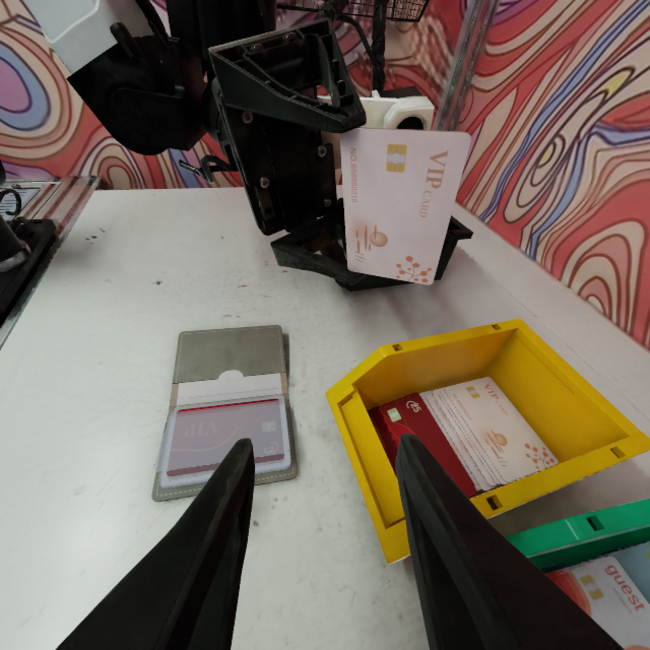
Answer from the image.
The real width of the pink card located at (394, 206) is roughly 5 centimetres.
The distance separating the pink card located at (394, 206) and the yellow bin located at (417, 368) is roughly 15 centimetres.
